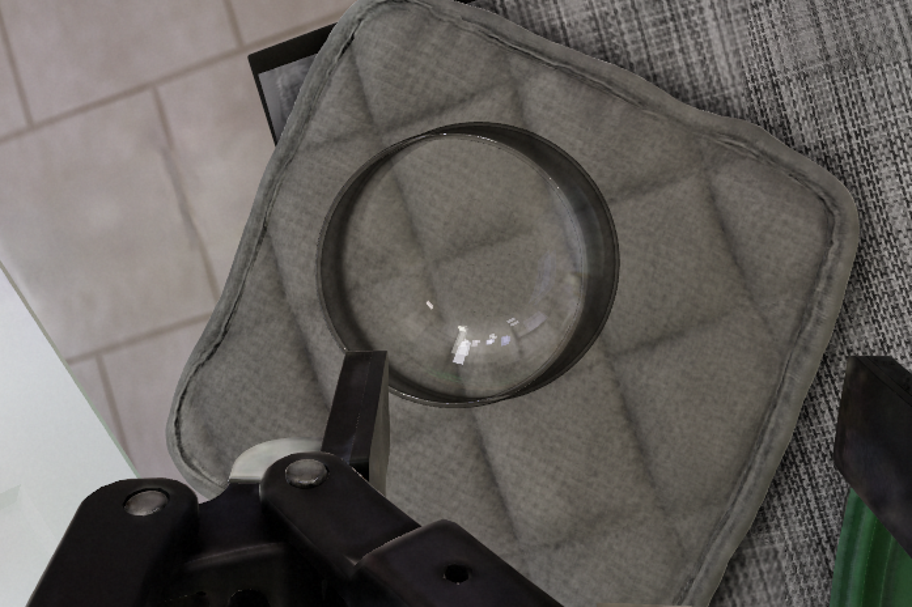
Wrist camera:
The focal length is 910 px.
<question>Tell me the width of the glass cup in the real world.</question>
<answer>Around 8.9 cm</answer>
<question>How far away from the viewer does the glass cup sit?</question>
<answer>Around 32.7 cm</answer>
